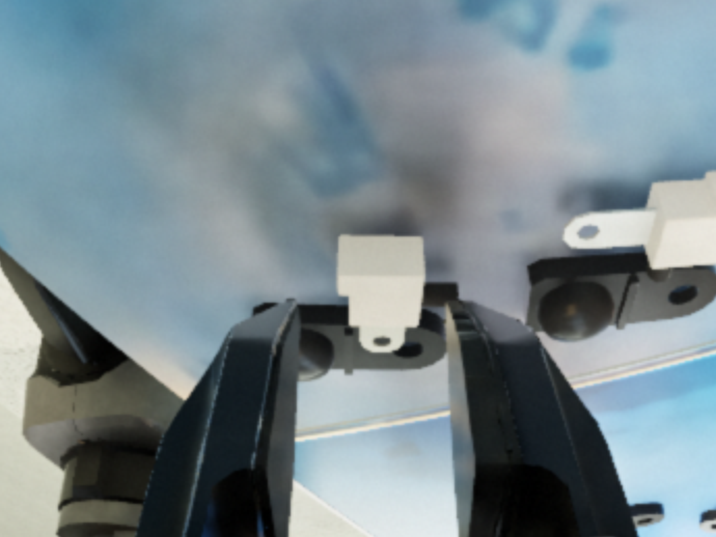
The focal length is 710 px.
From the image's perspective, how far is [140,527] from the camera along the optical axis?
3.07 inches

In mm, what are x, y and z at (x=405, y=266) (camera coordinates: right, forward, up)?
(9, 130, 0)

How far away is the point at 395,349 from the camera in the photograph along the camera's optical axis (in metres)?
0.157

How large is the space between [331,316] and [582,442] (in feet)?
0.242

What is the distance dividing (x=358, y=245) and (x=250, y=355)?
1.68 inches

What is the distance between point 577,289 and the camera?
0.450 ft

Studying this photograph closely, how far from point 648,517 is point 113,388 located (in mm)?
254

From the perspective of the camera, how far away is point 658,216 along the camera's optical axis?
0.119 metres

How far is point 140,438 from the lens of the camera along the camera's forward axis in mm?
338

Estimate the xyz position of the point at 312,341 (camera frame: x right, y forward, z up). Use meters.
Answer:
(-0.010, 0.151, -0.016)

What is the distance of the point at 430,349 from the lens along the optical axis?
159 mm

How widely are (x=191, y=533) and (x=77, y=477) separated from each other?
30.0cm

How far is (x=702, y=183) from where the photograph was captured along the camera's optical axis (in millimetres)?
120

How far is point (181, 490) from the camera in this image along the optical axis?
8.3cm
